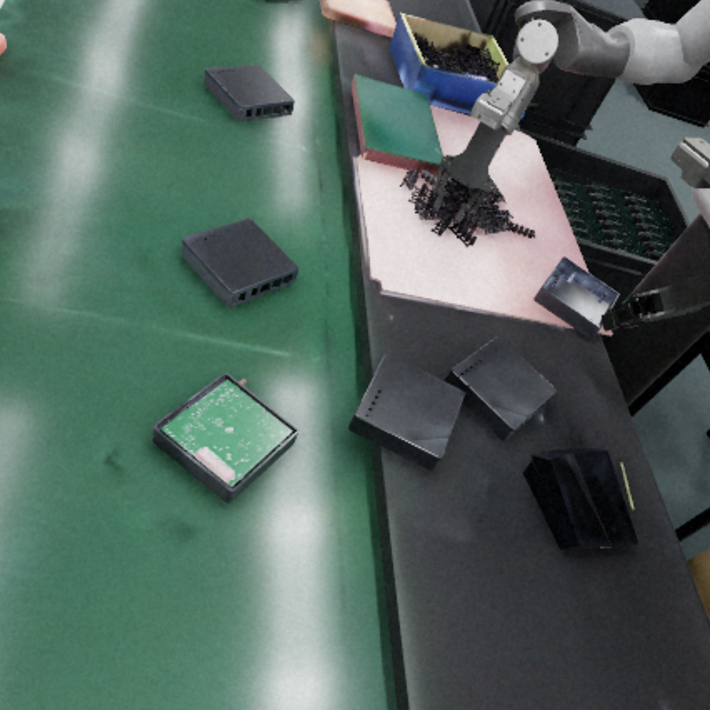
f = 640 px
How much more distant than the green slab seen at x=399, y=135 is the black crate seen at x=624, y=175?
[A] 65.9 cm [B] 37.2 cm [C] 116.6 cm
A

Can you tell how far the assembly seen at x=167, y=447 is from the camera?
[A] 34.8 cm [B] 69.1 cm [C] 17.5 cm [D] 137.1 cm
B

I'd like the distance from the camera to the pink mat seen at x=404, y=262.
[A] 94.2 cm [B] 21.4 cm [C] 44.9 cm
A

Can you tell how far the point at x=169, y=444 is from the camera?
[A] 140.2 cm [B] 68.4 cm [C] 287.6 cm
B

In three-dimensional space, how far apart are the green slab seen at x=399, y=135 and the pink mat seen at x=404, y=262?
[A] 29.5 cm [B] 12.8 cm [C] 19.4 cm [D] 8.4 cm
A

distance camera the point at x=587, y=329
[A] 167.8 cm [B] 94.7 cm [C] 297.1 cm
B

What's the 3D distance the black crate seen at x=624, y=175 to the point at x=377, y=17?
[A] 130.9 cm [B] 82.5 cm [C] 207.6 cm
B

